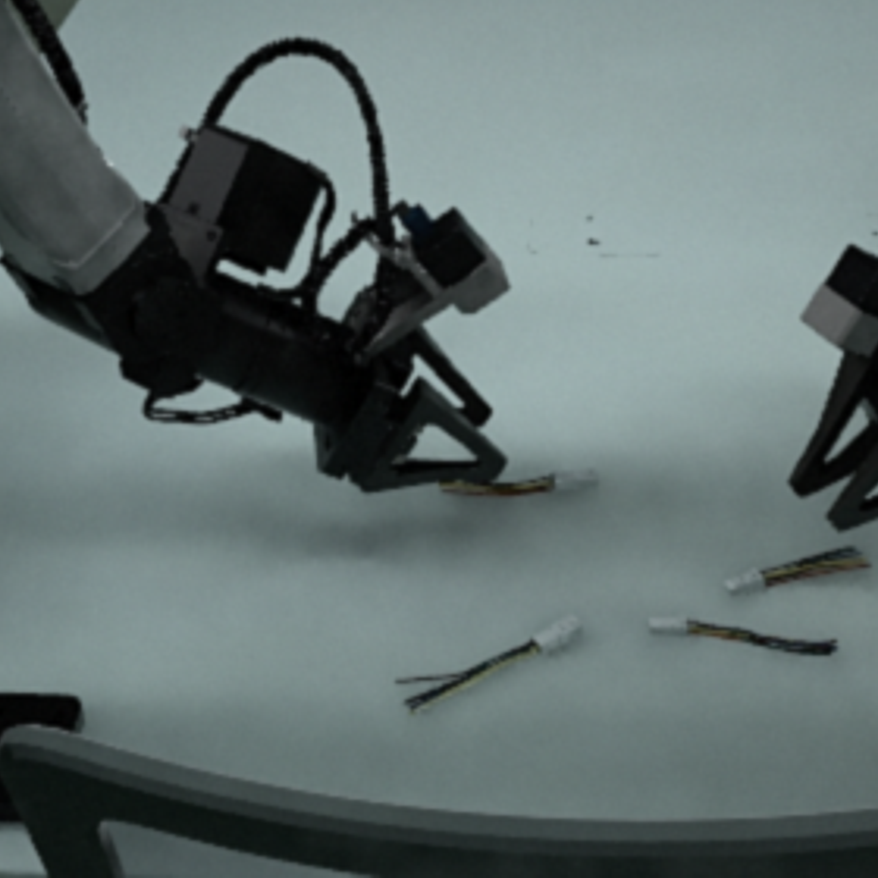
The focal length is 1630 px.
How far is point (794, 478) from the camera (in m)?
0.866
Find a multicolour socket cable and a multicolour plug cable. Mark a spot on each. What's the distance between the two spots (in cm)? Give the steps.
Multicolour socket cable: pixel (437, 694), depth ≈ 80.8 cm
Multicolour plug cable: pixel (757, 638), depth ≈ 83.5 cm
Difference across the image ≈ 16.5 cm
Depth difference = 83.5 − 80.8 = 2.7 cm
Distance = √(difference across the image² + depth difference²) = √(16.5² + 2.7²) = 16.7 cm
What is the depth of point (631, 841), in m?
0.526
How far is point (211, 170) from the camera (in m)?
0.833
